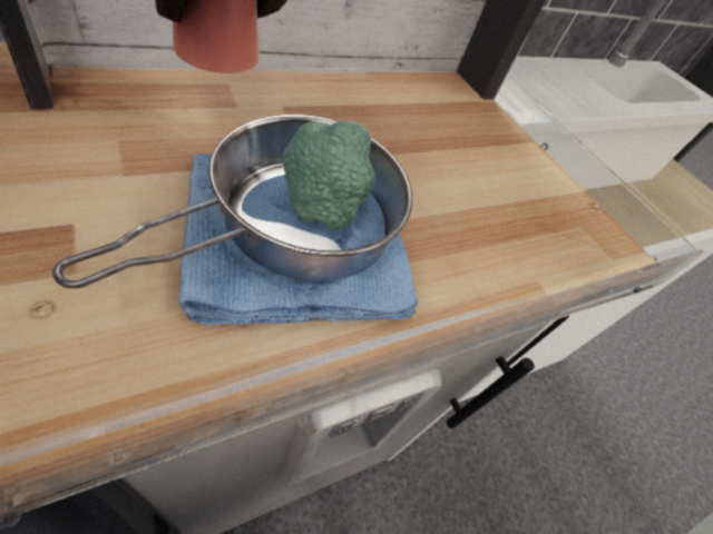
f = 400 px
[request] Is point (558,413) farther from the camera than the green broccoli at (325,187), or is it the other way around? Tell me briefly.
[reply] Point (558,413) is further away.
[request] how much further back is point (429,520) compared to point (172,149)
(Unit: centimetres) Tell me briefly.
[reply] Roughly 45.5 cm farther from the camera.
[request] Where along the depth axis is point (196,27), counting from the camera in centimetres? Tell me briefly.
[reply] That's 18.5 cm.
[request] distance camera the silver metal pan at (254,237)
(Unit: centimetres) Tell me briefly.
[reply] Looks like 16.8 cm.
